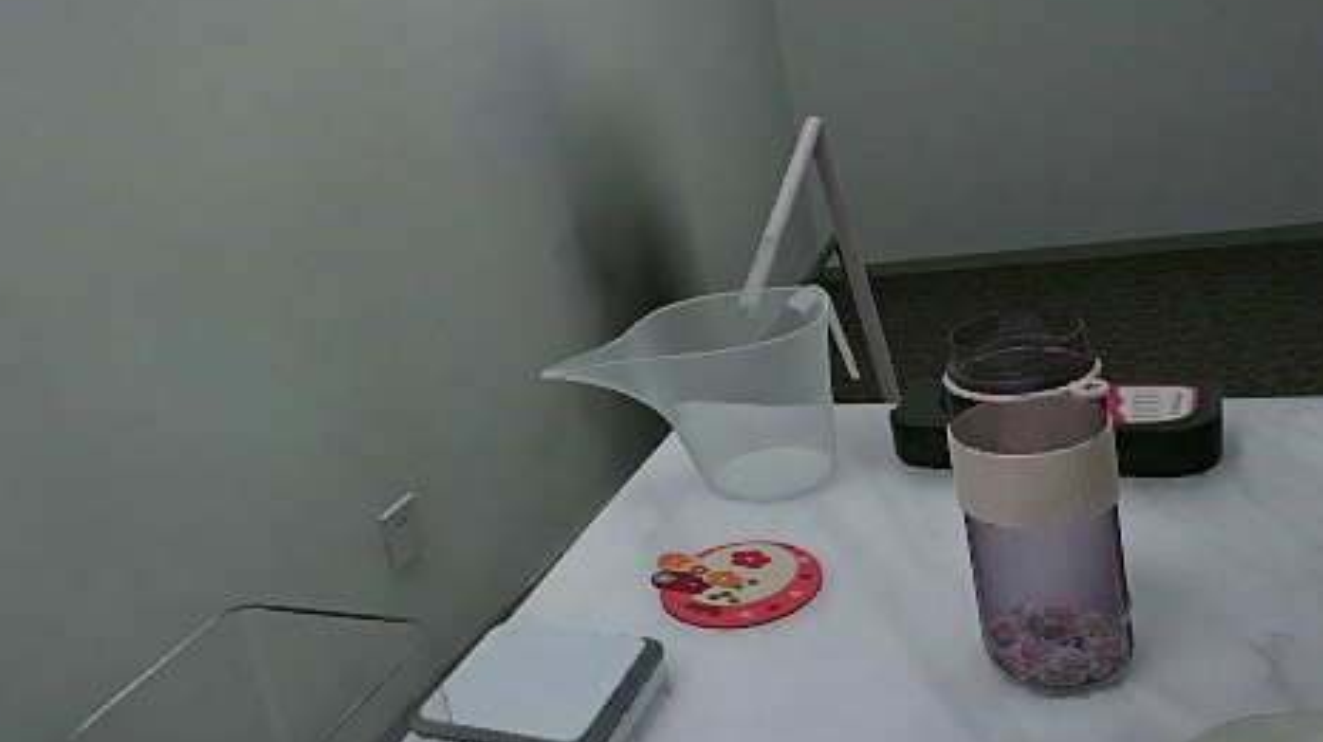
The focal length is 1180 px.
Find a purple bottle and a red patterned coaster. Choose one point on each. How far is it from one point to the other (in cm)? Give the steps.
Purple bottle: at (1065, 461), depth ≈ 60.1 cm
Red patterned coaster: at (709, 589), depth ≈ 83.3 cm
Gap across the image ≈ 18.3 cm
Depth gap = 83.3 - 60.1 = 23.2 cm
Total distance = √(gap across the image² + depth gap²) = √(18.3² + 23.2²) = 29.5 cm
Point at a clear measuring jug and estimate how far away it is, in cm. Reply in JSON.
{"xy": [763, 359], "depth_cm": 87.1}
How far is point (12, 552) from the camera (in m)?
1.437
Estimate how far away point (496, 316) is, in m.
2.394
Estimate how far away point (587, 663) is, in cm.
73.7
